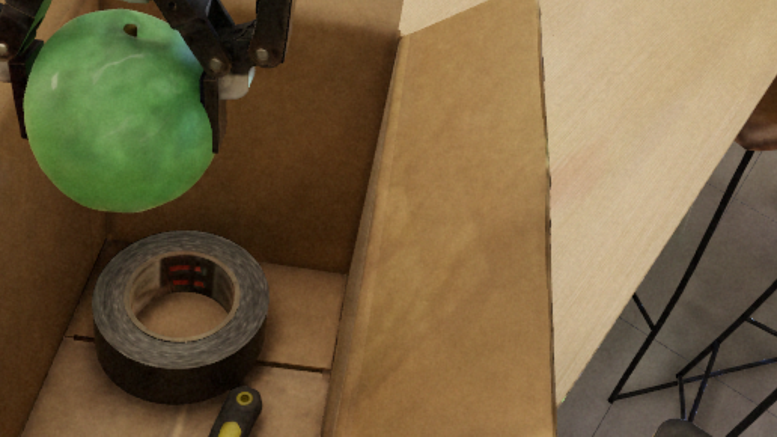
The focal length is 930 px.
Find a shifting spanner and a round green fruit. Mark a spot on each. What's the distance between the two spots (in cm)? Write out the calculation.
Shifting spanner: at (229, 419), depth ≈ 66.0 cm
Round green fruit: at (124, 154), depth ≈ 34.9 cm
Difference in the image plane ≈ 19.9 cm
Depth difference = 66.0 − 34.9 = 31.1 cm
Distance = √(difference in the image plane² + depth difference²) = √(19.9² + 31.1²) = 36.9 cm
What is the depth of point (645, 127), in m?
1.052
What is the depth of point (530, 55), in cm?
54.2
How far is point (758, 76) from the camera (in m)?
1.181
